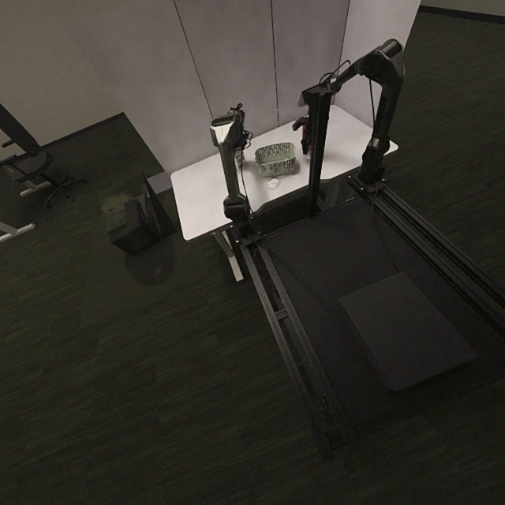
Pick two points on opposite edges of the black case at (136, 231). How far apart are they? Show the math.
Physical size ~ 51.9 cm
Edges: (124, 251), (149, 211)
Size in pixels = sqrt((149 - 124)**2 + (251 - 211)**2) = 47 px
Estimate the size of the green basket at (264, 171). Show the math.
Physical size ~ 21.8 cm
Edges: (255, 163), (295, 156)
Size in pixels = sqrt((295 - 255)**2 + (163 - 156)**2) = 41 px
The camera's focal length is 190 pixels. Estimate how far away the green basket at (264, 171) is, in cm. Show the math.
Depth = focal length * physical size / size in pixels = 190 * 21.8 / 41 = 101.0 cm
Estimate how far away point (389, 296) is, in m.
0.583
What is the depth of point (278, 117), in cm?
121.0
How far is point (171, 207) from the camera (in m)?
2.216
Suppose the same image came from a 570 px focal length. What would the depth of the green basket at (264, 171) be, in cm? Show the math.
Depth = focal length * physical size / size in pixels = 570 * 21.8 / 41 = 303.1 cm
